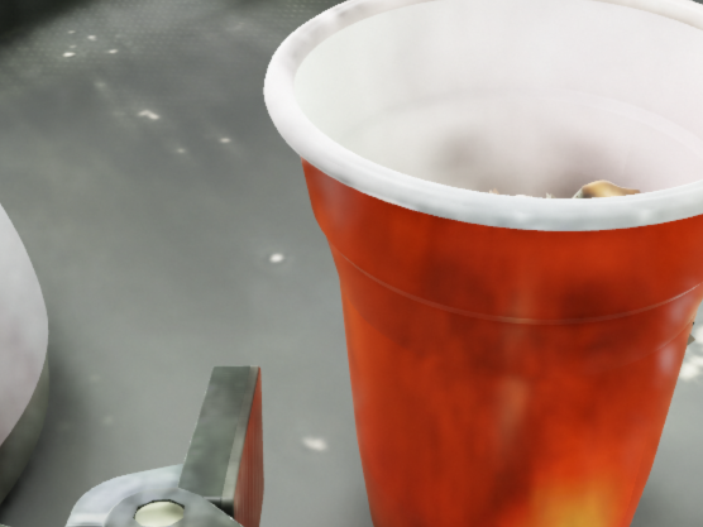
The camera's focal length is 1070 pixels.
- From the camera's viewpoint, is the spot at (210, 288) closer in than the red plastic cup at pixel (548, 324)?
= no
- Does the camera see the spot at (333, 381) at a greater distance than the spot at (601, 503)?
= yes
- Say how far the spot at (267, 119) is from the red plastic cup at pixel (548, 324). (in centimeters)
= 22.6
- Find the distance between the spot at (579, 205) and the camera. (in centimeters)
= 12.7
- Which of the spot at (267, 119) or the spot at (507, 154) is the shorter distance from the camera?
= spot at (507, 154)
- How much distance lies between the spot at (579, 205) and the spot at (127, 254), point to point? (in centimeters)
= 19.0
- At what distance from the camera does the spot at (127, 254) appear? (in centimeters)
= 29.5
